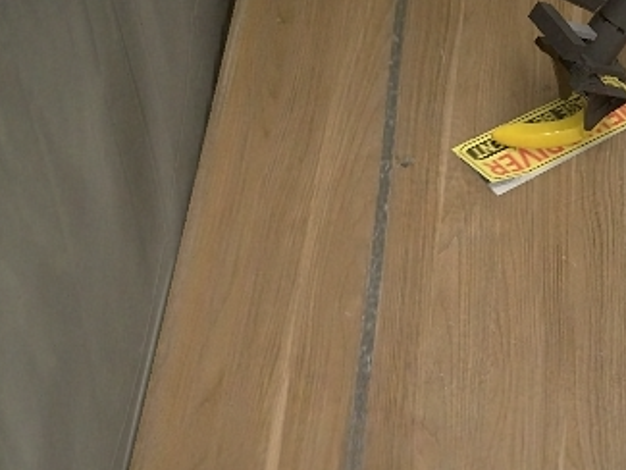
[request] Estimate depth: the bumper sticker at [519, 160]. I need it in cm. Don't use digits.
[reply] two hundred fifty-two centimetres
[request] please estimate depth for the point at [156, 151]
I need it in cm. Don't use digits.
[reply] two hundred thirty-two centimetres
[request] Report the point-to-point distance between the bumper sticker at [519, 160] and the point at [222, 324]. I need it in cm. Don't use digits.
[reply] forty-eight centimetres
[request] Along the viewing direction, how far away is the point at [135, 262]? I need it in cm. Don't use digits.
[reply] two hundred twenty centimetres
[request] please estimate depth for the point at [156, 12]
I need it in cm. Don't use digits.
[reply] two hundred thirty-seven centimetres
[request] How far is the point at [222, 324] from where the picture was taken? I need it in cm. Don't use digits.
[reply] two hundred thirty-six centimetres
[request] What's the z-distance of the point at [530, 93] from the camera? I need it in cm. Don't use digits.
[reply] two hundred sixty-one centimetres
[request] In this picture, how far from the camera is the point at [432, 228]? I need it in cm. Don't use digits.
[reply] two hundred forty-five centimetres
